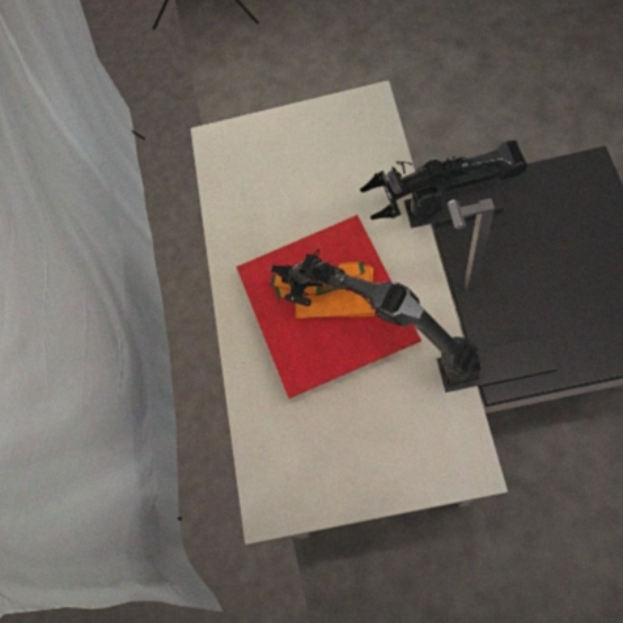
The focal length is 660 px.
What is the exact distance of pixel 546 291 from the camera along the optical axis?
207.8 cm

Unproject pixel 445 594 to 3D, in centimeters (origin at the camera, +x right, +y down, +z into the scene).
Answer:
(49.6, 104.7, 245.7)

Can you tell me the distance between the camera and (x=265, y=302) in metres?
2.091

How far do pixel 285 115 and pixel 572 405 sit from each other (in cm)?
159.0

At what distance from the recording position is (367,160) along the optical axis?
2.324 meters

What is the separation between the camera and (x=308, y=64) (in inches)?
136.22

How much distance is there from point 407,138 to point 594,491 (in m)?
1.779

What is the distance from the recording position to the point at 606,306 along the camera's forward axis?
2.033 meters

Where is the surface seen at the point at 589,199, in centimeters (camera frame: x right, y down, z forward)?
(91.3, -36.7, 217.2)

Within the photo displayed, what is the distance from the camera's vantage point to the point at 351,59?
3432 mm

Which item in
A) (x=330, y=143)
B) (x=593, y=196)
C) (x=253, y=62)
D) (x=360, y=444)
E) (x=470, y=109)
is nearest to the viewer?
(x=360, y=444)

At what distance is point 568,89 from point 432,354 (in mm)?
1870

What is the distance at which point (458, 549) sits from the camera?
250.8 centimetres

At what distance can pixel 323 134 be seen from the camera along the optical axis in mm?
2391

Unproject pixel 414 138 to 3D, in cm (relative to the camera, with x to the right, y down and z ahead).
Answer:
(49.8, -84.1, 320.3)

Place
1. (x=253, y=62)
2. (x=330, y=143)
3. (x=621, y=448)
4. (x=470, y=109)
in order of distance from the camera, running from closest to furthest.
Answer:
(x=330, y=143), (x=621, y=448), (x=470, y=109), (x=253, y=62)

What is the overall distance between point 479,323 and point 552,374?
0.862 feet

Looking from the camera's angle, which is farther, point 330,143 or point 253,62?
point 253,62

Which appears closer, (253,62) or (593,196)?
(593,196)

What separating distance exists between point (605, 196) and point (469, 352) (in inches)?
30.83

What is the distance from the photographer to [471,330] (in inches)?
81.34

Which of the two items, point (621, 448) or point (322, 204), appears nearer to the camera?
point (322, 204)

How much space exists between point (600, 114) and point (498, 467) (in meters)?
2.011
